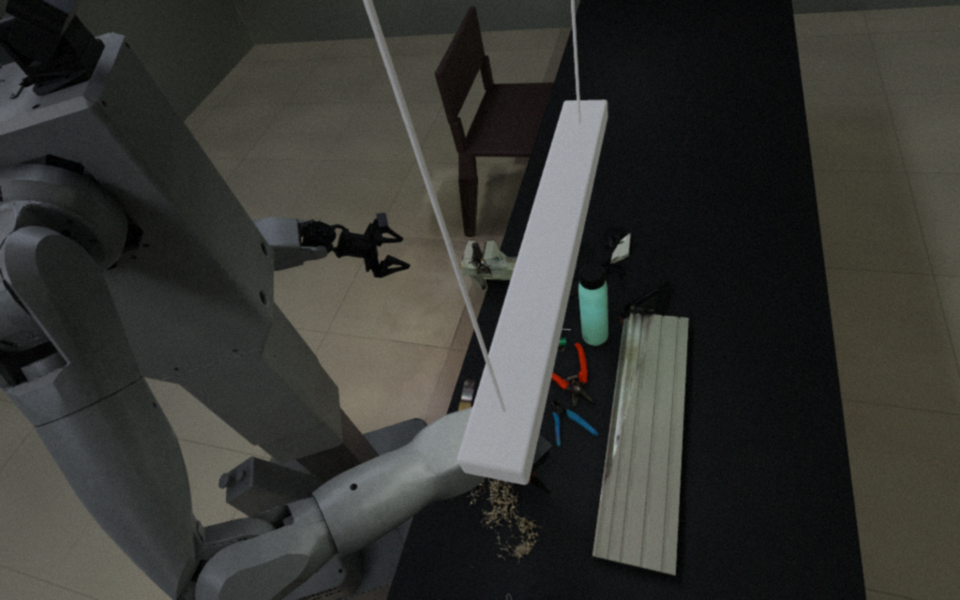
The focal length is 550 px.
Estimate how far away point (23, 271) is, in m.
0.558
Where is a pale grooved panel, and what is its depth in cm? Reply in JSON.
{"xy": [653, 388], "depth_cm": 116.7}
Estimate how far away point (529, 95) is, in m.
2.575
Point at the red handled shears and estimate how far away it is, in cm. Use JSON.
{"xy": [582, 375], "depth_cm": 122.7}
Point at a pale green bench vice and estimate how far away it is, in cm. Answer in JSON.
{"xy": [503, 270], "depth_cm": 139.6}
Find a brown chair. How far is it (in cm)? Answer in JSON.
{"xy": [513, 132], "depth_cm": 242.5}
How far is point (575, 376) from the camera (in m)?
1.233
